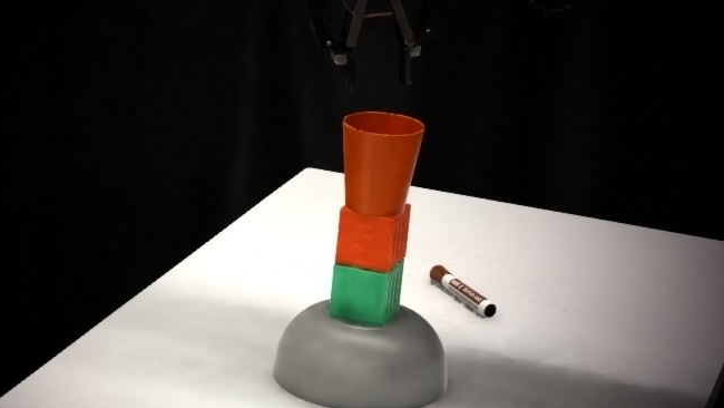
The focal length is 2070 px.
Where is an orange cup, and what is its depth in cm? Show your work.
Location: (371, 168)
Opposite edges: (344, 164), (415, 164)
Span in the image = 415 - 344 = 71 px
Actual span: about 6.7 cm
Depth = focal length * actual span / span in the image = 2070 * 6.7 / 71 = 195.3 cm
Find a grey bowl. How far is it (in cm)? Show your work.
Location: (358, 370)
Opposite edges: (276, 350), (446, 363)
Span in the image = sqrt((446 - 276)^2 + (363 - 350)^2) = 170 px
Actual span: about 16.5 cm
Depth = focal length * actual span / span in the image = 2070 * 16.5 / 170 = 200.9 cm
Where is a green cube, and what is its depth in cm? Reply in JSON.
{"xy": [348, 294], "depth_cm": 197.7}
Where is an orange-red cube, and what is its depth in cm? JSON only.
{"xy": [384, 249], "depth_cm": 195.3}
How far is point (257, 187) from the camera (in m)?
2.979
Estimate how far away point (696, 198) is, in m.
2.732
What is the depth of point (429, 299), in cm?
226.1
